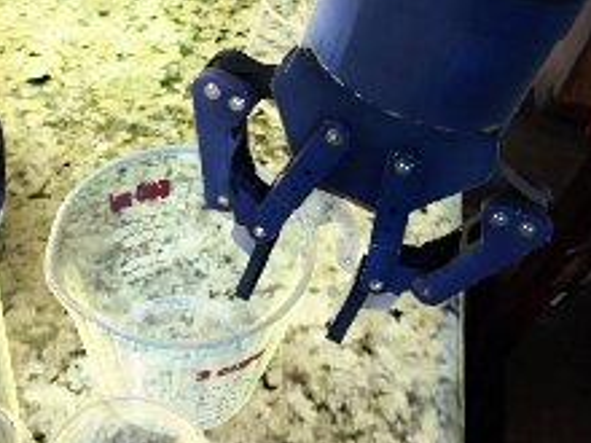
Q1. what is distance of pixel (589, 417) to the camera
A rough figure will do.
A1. 148 cm

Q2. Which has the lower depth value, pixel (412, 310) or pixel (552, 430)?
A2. pixel (412, 310)

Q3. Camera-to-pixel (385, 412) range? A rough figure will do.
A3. 40 cm

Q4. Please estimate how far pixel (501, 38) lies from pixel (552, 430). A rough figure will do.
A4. 140 cm

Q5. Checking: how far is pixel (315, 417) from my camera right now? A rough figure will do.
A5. 39 cm

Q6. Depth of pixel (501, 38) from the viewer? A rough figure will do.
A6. 20 cm

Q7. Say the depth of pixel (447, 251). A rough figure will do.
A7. 29 cm

